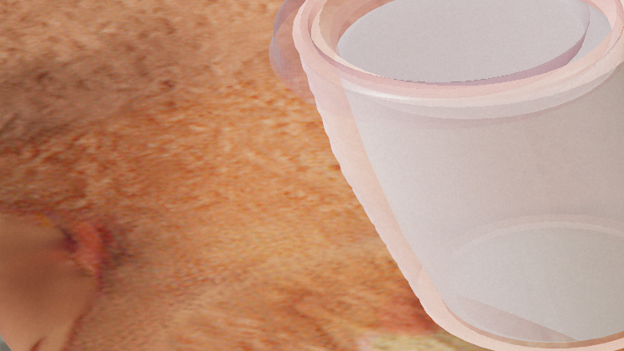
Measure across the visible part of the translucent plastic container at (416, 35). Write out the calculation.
Real size ≈ 4.5 cm
Edges: (273, 27), (612, 48)
Apparent size = √((612 − 273)² + (48 − 27)²) = 340 px
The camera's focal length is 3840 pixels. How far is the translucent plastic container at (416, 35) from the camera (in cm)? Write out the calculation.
Distance = focal length × real size ÷ apparent size = 3840 × 4.5 ÷ 340 = 50.8 cm
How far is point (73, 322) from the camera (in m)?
0.52
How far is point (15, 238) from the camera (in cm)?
54.3
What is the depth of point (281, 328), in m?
0.52
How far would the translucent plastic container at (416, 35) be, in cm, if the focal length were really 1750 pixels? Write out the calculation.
Distance = focal length × real size ÷ apparent size = 1750 × 4.5 ÷ 340 = 23.2 cm
